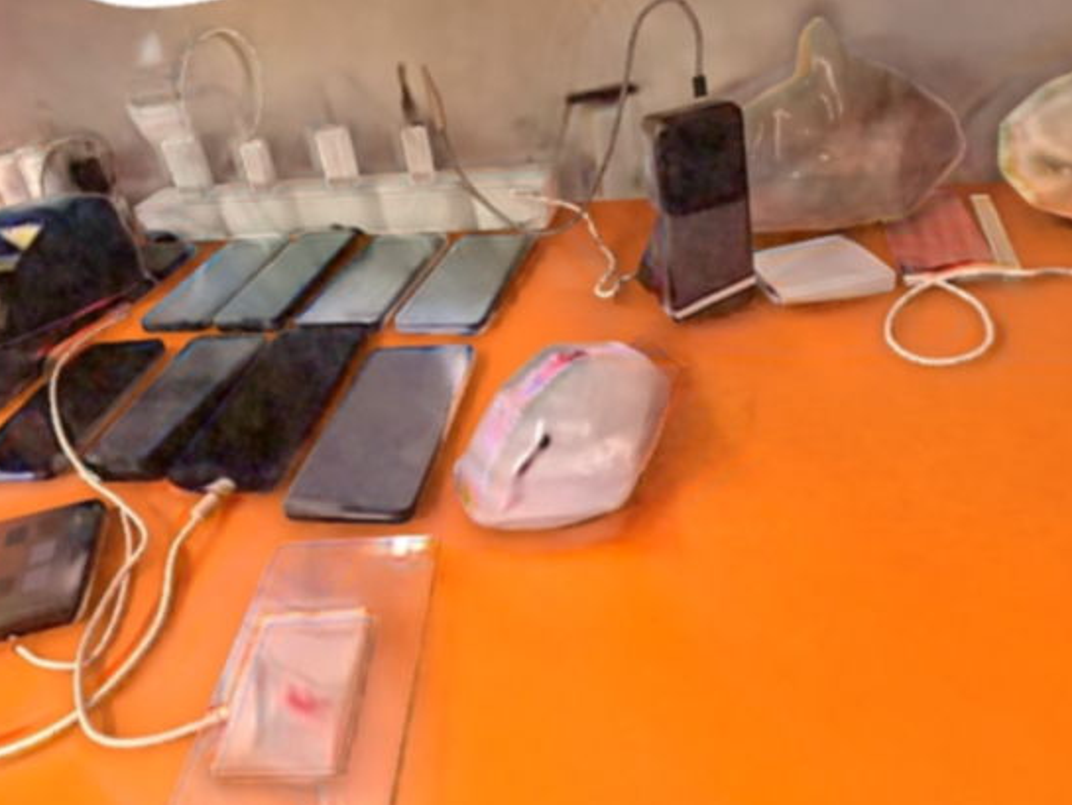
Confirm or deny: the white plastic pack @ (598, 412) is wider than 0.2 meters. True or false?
False.
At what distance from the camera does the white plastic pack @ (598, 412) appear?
Approx. 0.407 meters.
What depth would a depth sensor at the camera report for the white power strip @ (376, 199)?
Approx. 0.769 meters.
